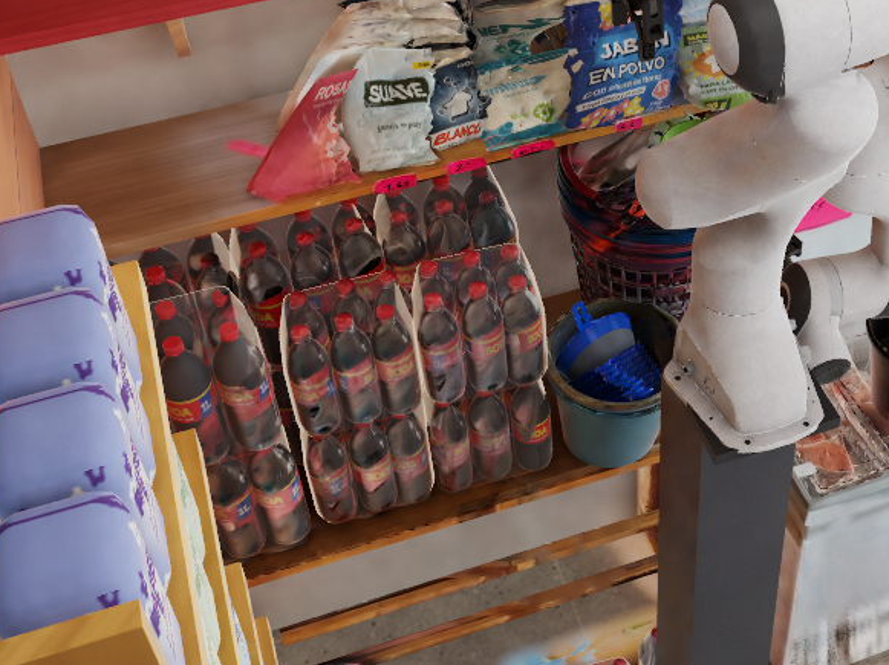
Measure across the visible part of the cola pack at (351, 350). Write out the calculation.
True size ≈ 24.9 cm
Edge pixels: (334, 282), (369, 423)
Size in pixels = √((369 - 334)² + (423 - 282)²) = 145 px
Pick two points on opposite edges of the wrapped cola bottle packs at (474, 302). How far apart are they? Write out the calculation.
True size ≈ 25.2 cm
Edge pixels: (464, 252), (492, 392)
Size in pixels = √((492 - 464)² + (392 - 252)²) = 143 px
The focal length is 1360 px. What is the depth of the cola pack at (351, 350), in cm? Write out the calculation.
Depth = focal length × true size / size in pixels = 1360 × 24.9 / 145 = 233.5 cm
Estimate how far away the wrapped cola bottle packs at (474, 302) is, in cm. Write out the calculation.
Depth = focal length × true size / size in pixels = 1360 × 25.2 / 143 = 239.7 cm
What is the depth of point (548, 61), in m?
2.126
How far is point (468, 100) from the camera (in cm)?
212.9
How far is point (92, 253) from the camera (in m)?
1.223
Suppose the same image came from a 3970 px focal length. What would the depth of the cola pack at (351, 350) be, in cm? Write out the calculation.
Depth = focal length × true size / size in pixels = 3970 × 24.9 / 145 = 681.7 cm
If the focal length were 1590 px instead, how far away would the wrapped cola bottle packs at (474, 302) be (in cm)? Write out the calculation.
Depth = focal length × true size / size in pixels = 1590 × 25.2 / 143 = 280.2 cm
